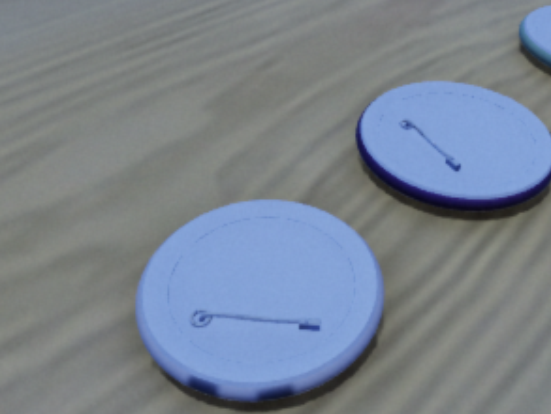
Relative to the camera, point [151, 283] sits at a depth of 10.8 cm.
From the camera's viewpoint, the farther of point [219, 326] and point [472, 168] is point [472, 168].
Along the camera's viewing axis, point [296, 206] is 12.2 cm out.
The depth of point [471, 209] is 12.5 cm.
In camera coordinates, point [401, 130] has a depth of 14.3 cm.
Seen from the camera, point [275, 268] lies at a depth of 11.2 cm.
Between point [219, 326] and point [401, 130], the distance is 6.9 cm.
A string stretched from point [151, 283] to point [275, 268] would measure 2.2 cm.
